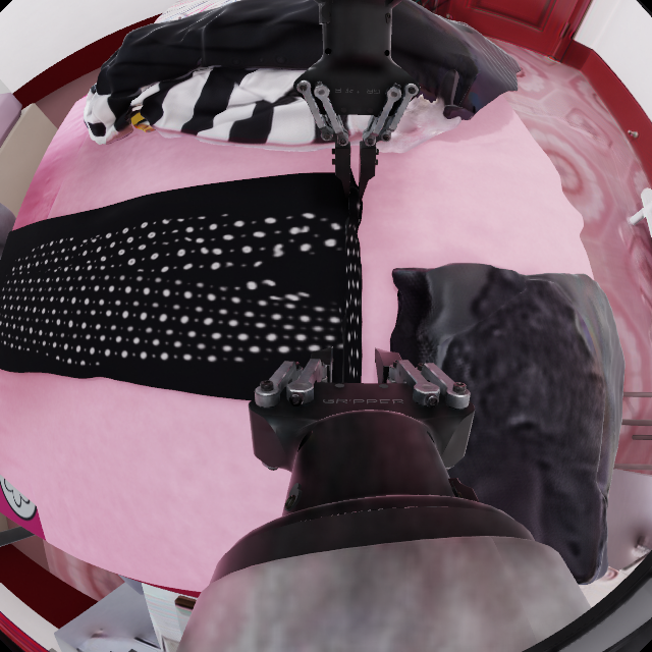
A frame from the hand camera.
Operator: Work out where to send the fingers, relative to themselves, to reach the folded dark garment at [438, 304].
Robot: The fingertips need to go 7 cm right, 4 cm up and 1 cm forward.
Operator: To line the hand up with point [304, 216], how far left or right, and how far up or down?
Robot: Just 4 cm left and 11 cm up.
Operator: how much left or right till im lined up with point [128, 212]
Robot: Something like 25 cm left.
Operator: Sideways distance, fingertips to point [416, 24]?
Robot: About 7 cm right, I think.
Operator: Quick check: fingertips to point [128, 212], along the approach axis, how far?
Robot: Around 7 cm forward.
